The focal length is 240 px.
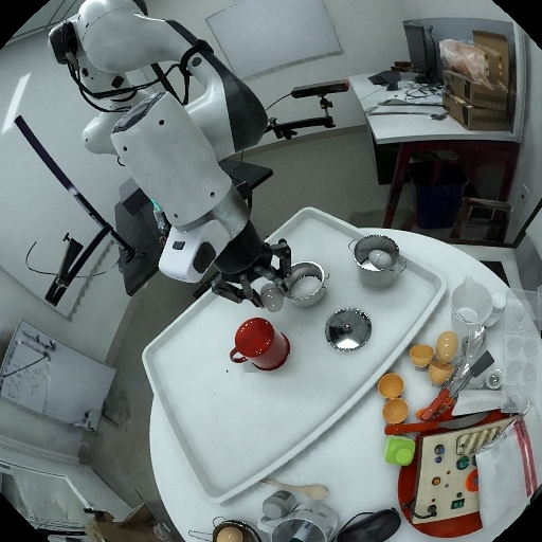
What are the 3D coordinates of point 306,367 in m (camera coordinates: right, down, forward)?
(0.068, 0.187, 0.435)

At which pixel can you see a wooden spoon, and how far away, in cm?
(310,489), 28.8 cm

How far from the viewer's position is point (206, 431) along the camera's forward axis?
416mm

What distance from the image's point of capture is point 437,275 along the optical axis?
40.7 cm

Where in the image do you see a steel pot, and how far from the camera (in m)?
[368, 277], 0.458 m

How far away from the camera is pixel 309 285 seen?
0.547 meters

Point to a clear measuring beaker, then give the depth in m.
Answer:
(476, 302), 0.329 m

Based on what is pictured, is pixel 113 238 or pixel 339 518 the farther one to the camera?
pixel 113 238

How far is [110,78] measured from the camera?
353 millimetres

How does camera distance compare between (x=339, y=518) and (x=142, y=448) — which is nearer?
(x=339, y=518)

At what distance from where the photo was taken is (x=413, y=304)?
423 mm

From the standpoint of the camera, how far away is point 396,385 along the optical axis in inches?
13.70

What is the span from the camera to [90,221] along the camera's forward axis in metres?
1.551

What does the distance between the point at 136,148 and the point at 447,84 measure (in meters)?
1.447

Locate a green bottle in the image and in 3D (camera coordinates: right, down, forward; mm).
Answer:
(400,452), at (158, 221, 204)

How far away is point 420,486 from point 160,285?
2206 mm

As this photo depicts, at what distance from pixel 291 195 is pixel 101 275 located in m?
1.799

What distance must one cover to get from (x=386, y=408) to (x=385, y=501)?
0.573ft

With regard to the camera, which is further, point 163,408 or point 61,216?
point 61,216

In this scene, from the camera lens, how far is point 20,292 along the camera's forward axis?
993 mm

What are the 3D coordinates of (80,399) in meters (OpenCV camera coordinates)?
(-1.455, 0.985, 1.249)
